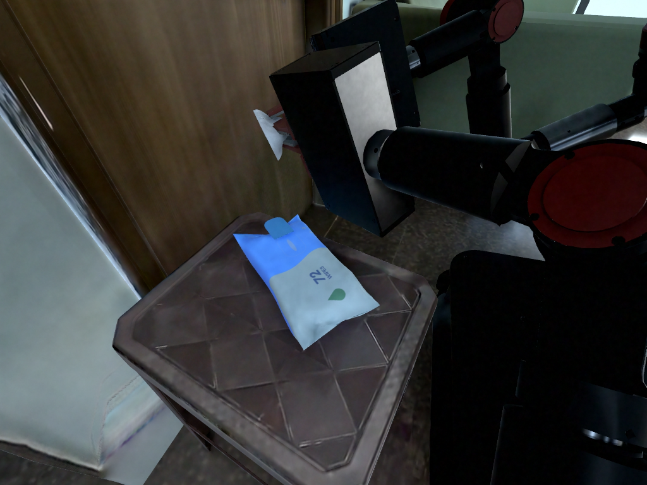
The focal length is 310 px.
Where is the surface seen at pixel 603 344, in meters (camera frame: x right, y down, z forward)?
(0.128, 0.046, 0.143)

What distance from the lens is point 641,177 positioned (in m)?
0.120

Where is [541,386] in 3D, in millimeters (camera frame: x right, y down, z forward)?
(99, 65, 142)

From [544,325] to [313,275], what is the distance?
0.269 m

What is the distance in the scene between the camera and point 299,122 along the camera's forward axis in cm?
26.1

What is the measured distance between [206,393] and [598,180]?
382 millimetres

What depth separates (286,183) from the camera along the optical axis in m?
1.141

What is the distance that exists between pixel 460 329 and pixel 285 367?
414mm

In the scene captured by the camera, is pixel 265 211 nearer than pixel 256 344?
No

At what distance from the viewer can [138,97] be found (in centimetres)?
54.1

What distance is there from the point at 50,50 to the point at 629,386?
647 mm

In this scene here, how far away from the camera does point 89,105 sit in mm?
475

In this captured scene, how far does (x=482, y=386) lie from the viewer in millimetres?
554

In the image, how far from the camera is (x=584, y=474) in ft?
0.395

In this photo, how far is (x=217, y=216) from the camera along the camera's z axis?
83.3 centimetres

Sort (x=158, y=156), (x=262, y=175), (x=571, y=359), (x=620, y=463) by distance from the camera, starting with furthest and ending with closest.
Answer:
(x=262, y=175) > (x=158, y=156) > (x=571, y=359) > (x=620, y=463)

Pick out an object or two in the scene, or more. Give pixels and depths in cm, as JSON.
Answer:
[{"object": "white wet wipe", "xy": [273, 138], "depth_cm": 34.3}]

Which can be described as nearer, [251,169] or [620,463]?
[620,463]
